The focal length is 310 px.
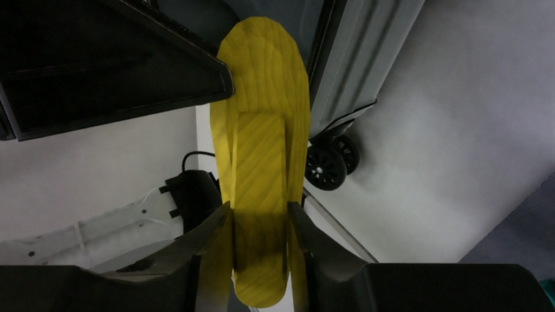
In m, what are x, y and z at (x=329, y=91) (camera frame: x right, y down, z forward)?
(0.039, -0.047, 0.227)

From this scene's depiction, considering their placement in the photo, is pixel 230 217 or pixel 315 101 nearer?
pixel 230 217

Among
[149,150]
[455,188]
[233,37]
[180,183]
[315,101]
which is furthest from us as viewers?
[149,150]

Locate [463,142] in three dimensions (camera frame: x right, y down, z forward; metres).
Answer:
(0.150, -0.011, 0.249)

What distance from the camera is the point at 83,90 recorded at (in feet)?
0.411

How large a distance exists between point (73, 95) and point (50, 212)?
67.4 cm

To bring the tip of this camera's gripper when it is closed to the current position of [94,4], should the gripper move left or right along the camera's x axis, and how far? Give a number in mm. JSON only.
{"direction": "left", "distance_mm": 62}

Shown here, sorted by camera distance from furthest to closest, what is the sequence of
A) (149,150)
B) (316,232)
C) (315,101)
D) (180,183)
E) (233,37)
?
(149,150), (180,183), (315,101), (233,37), (316,232)

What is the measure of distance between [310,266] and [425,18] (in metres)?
0.245

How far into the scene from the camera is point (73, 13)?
0.385 feet

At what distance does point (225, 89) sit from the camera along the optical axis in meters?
0.128

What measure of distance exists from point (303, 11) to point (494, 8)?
0.182 m

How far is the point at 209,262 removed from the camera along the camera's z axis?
0.296 ft

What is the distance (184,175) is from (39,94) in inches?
12.48

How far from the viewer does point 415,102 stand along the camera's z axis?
0.898 feet

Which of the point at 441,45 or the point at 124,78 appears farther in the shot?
the point at 441,45

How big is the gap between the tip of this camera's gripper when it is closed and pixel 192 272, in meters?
0.070

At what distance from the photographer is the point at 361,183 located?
35.6 centimetres

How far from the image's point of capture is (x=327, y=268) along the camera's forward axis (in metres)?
0.074

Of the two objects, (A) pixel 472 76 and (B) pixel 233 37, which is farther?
(A) pixel 472 76

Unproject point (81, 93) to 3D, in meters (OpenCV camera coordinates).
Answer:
(-0.080, -0.025, 0.126)

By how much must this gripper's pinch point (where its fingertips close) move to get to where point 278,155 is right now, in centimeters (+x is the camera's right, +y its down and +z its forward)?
(0.8, -2.0, -0.9)

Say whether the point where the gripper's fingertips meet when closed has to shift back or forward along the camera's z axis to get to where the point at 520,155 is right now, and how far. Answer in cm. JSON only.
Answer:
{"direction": "forward", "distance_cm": 7.2}

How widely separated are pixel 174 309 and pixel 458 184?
0.261 meters

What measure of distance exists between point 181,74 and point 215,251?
73mm

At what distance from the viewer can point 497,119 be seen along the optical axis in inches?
8.85

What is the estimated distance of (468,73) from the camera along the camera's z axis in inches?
9.15
